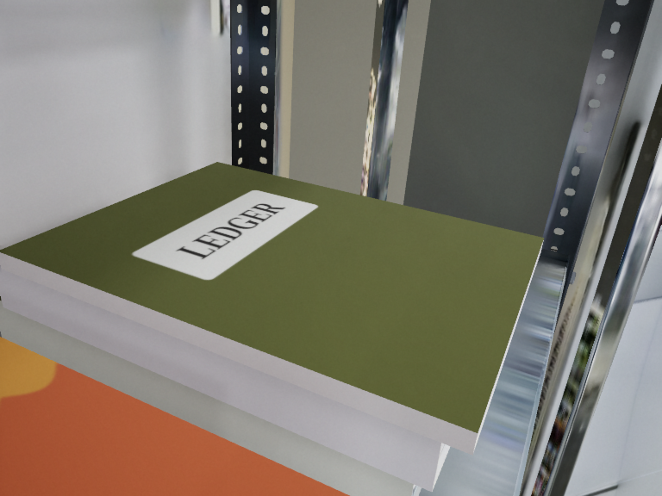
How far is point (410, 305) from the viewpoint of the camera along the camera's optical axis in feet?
0.910

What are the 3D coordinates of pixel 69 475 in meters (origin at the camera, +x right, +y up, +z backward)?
(-0.076, -0.066, -0.158)

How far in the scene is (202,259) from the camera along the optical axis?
12.04 inches

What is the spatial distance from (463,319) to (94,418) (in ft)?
0.558

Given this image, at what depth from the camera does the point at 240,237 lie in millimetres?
334

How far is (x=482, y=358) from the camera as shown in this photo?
9.52 inches

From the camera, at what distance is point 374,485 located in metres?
0.252

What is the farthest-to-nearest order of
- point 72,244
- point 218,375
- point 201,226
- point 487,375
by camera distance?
point 201,226, point 72,244, point 218,375, point 487,375

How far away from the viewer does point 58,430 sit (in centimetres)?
17.2

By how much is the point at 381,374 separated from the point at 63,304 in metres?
0.185

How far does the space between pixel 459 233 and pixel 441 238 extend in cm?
1.6

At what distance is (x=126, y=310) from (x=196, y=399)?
0.060m

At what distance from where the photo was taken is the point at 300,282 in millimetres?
290

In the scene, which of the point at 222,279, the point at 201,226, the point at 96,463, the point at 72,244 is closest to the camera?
the point at 96,463

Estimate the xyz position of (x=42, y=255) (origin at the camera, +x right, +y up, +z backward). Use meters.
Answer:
(-0.158, -0.004, -0.298)

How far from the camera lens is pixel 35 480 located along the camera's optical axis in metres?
0.156

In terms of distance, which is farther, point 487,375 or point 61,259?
point 61,259

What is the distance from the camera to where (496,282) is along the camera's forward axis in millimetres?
305

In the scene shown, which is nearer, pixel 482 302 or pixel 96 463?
pixel 96 463

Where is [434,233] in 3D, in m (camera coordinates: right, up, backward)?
(0.068, 0.009, -0.358)

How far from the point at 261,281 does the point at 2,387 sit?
0.427 ft

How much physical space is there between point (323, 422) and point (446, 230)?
0.559 feet

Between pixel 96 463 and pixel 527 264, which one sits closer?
pixel 96 463
